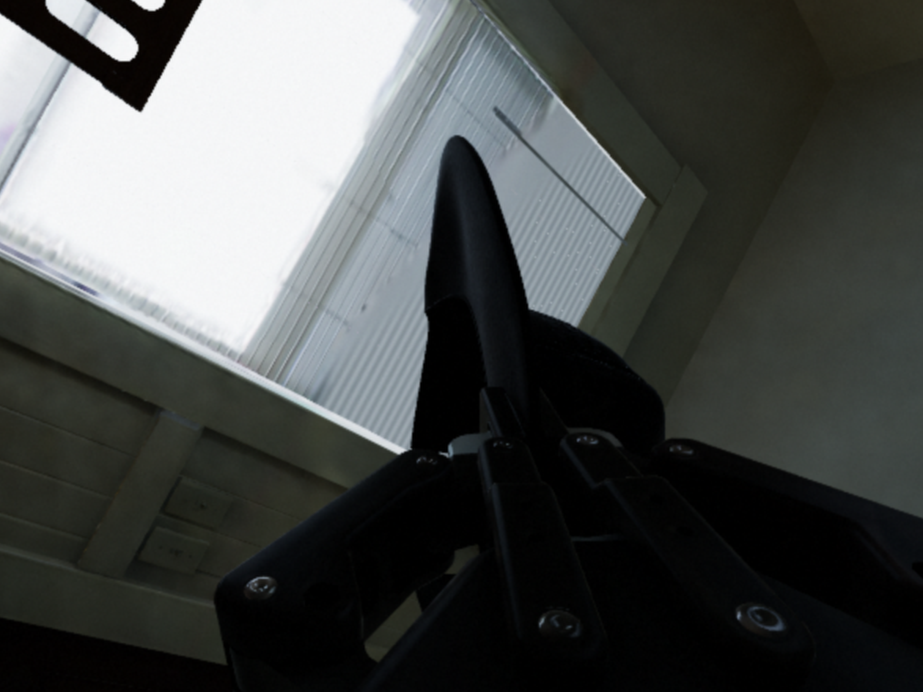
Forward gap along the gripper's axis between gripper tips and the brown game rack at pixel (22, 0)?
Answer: 209 mm.
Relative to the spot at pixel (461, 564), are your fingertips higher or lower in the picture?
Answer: Higher.
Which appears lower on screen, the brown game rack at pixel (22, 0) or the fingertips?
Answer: The fingertips.
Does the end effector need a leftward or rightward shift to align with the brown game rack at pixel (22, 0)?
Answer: Left.
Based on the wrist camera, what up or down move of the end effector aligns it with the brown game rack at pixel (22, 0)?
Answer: 158 mm up.
